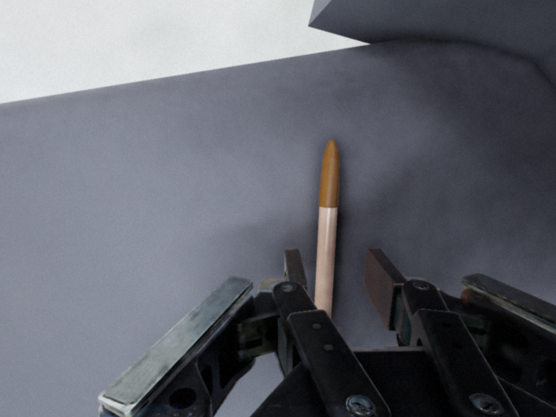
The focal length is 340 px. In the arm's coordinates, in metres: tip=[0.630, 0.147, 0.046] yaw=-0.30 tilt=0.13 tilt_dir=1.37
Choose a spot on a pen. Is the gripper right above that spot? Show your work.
Pen: at (330, 230)
Where the gripper would land: (327, 259)
Gap right in the image ≈ 0.001 m
Gap up in the image ≈ 0.016 m
Image right, in the arm's axes = (cos(yaw), sin(yaw)) = (cos(-0.30), sin(-0.30)) = (0.955, -0.296)
Image up, in the arm's axes = (-sin(yaw), cos(yaw)) = (0.296, 0.955)
Move = gap right × image right + gap up × image up = 0.001 × (0.955, -0.296) + 0.016 × (0.296, 0.955) = (0.006, 0.015) m
Goal = tip + move = (0.630, 0.147) + (0.006, 0.015) = (0.636, 0.162) m
Length of the move = √(0.006² + 0.015²) = 0.016 m
Lined up (within 0.02 m)? 0.016 < 0.02, so yes
